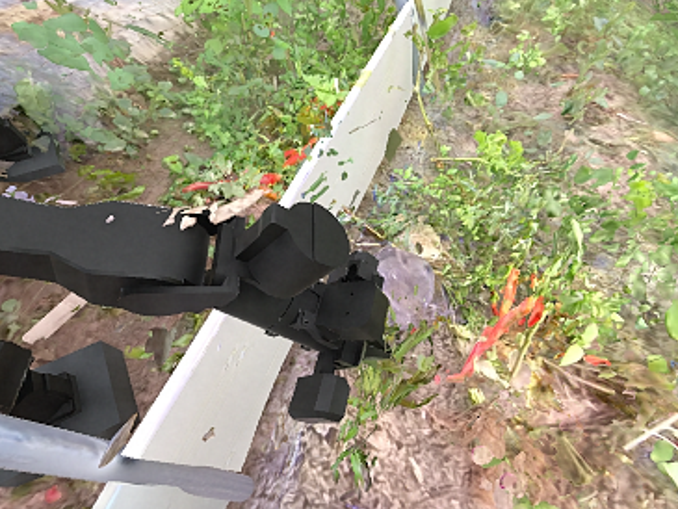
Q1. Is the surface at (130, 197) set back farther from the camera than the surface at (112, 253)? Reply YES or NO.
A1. YES

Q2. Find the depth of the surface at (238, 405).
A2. 47.3 cm

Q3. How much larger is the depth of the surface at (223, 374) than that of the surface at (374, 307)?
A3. 12.5 cm

